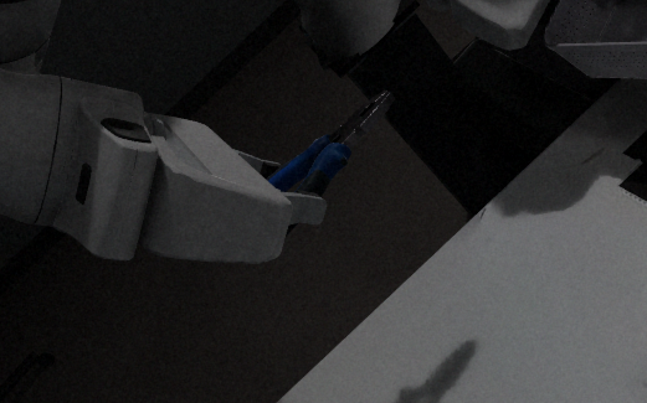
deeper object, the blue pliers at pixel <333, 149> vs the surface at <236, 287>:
surface at <236, 287>
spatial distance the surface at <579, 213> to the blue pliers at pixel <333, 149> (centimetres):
22.6
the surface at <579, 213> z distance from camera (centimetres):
57.7
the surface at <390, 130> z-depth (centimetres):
231.9
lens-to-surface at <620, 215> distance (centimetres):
54.9
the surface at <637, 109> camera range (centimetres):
60.6
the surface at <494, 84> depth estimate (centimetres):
112.5
